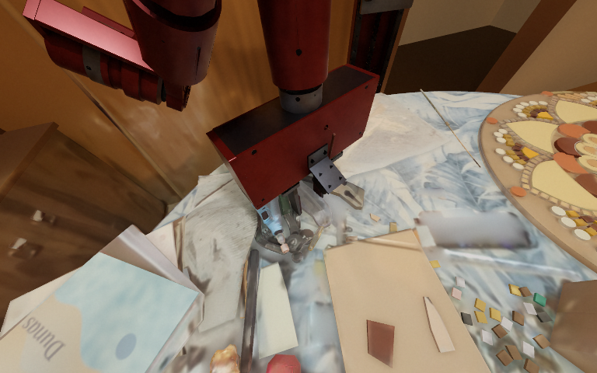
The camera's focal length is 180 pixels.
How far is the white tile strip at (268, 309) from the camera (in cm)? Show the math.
True size ≈ 4.2 cm
Edges: (256, 312), (289, 306)
Size in pixels = √((289 - 256)² + (312 - 306)²) = 34 px
Distance = focal length × true size / size in pixels = 180 × 4.2 / 34 = 22.2 cm
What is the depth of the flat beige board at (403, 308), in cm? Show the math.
True size ≈ 14.0 cm
Edges: (335, 322), (450, 300)
Size in pixels = √((450 - 335)² + (322 - 300)²) = 117 px
Distance = focal length × true size / size in pixels = 180 × 14.0 / 117 = 21.5 cm
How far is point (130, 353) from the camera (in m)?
0.175
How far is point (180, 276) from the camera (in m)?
0.219
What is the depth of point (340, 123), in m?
0.180
